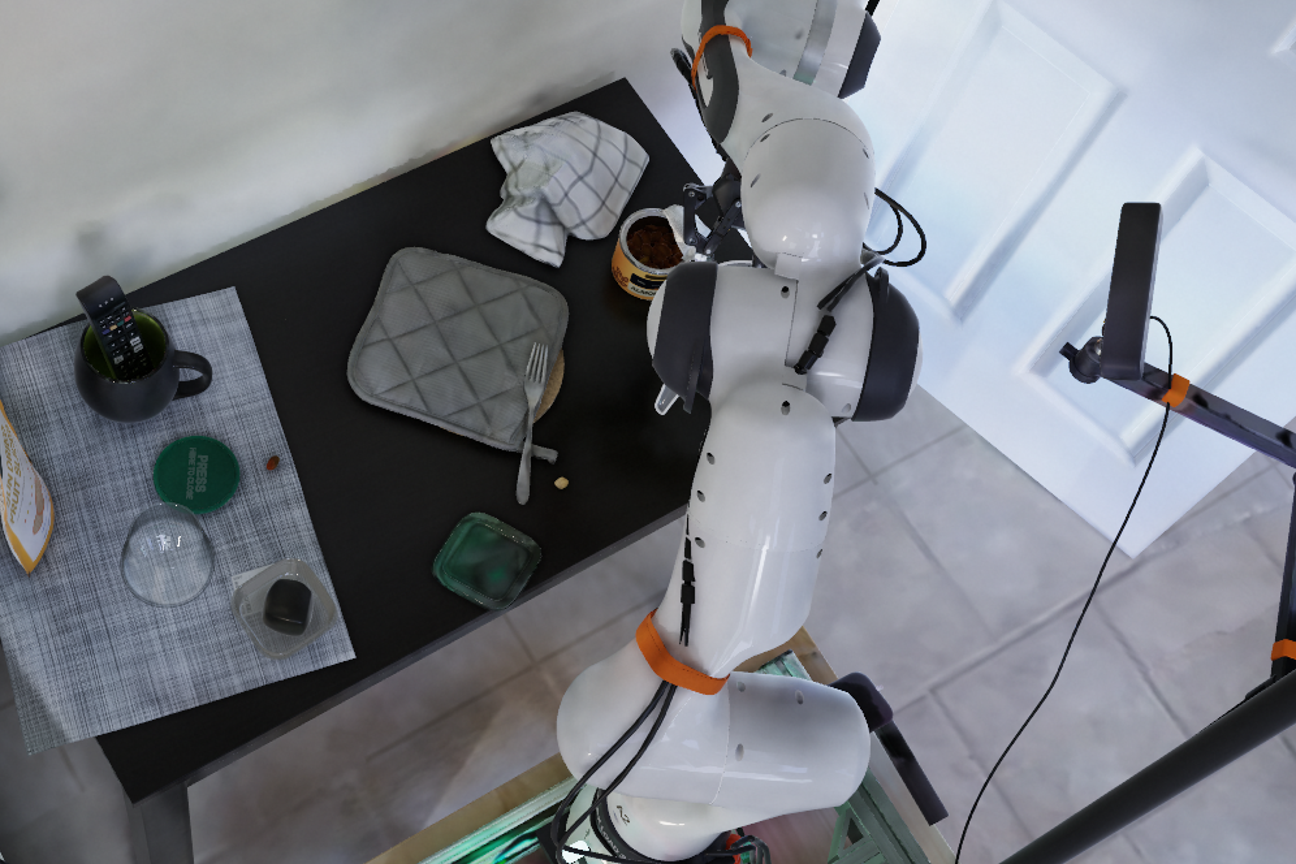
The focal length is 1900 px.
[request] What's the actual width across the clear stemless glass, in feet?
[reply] 0.3 feet, roughly.
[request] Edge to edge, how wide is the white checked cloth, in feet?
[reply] Looks like 0.5 feet.
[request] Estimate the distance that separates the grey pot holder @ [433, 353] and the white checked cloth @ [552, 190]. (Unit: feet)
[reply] It comes to 0.8 feet.
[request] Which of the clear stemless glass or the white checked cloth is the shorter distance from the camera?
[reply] Going with the clear stemless glass.
